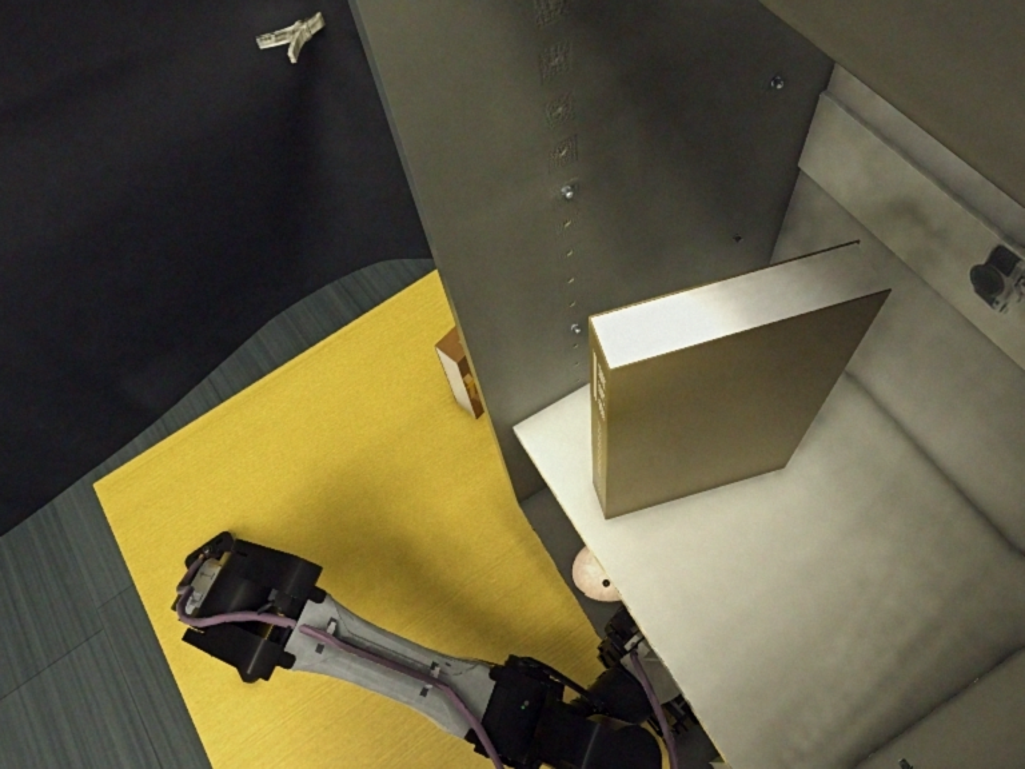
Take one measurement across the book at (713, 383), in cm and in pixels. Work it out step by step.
Physical size ≈ 17.3 cm
Edges: (591, 419), (860, 342)
Size in the image = √((860 - 591)² + (419 - 342)²) = 280 px
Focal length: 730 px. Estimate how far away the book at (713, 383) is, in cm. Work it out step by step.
Depth = focal length × physical size / size in the image = 730 × 17.3 / 280 = 45.1 cm
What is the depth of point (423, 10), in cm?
31.2
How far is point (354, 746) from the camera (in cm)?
87.3
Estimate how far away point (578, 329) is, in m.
0.589
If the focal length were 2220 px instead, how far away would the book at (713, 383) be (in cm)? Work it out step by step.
Depth = focal length × physical size / size in the image = 2220 × 17.3 / 280 = 137.2 cm
